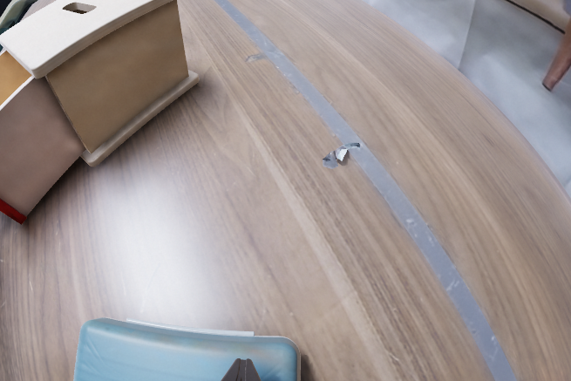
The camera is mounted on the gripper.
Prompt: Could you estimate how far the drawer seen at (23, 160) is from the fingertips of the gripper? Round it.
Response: about 21 centimetres

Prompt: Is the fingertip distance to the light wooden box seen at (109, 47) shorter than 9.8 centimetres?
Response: no

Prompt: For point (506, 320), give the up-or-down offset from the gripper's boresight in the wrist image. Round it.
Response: down by 6 centimetres

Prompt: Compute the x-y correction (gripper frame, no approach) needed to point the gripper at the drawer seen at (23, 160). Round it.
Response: left by 18 centimetres and up by 4 centimetres

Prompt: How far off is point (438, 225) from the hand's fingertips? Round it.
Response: about 19 centimetres

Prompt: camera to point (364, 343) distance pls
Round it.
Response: about 15 centimetres

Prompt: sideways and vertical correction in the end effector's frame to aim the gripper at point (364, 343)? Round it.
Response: right by 8 centimetres and down by 6 centimetres

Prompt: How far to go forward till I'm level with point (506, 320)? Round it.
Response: about 3 centimetres

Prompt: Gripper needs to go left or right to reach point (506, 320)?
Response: right

